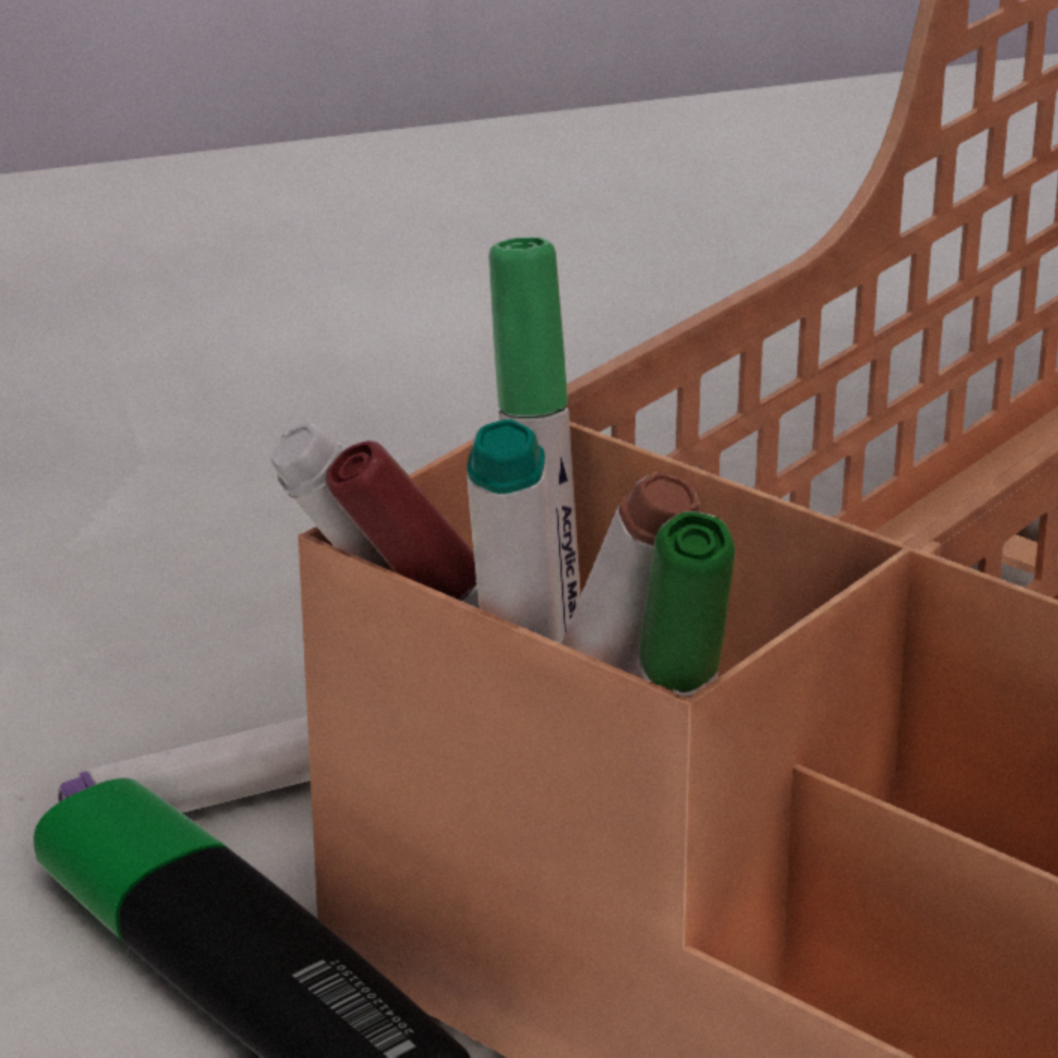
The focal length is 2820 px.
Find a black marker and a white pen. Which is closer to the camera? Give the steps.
Black marker: at (185, 916), depth: about 51.2 cm
White pen: at (520, 601), depth: about 45.6 cm
Depths: 45.6 < 51.2
Closer to the camera: white pen
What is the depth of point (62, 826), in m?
0.541
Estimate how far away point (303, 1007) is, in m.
0.489
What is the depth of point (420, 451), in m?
0.705
